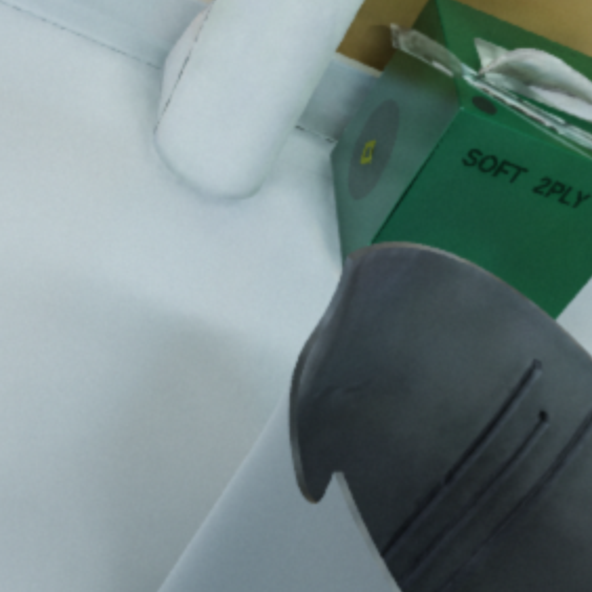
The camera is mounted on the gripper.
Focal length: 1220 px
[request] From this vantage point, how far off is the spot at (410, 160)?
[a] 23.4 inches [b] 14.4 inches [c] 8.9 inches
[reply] a
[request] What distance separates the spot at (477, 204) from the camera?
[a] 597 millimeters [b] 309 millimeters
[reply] a
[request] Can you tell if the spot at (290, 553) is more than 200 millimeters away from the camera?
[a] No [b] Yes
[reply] b
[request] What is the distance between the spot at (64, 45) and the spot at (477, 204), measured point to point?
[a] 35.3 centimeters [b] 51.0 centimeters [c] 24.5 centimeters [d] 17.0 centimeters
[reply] c
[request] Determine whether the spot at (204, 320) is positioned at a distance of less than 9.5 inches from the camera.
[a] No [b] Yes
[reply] a
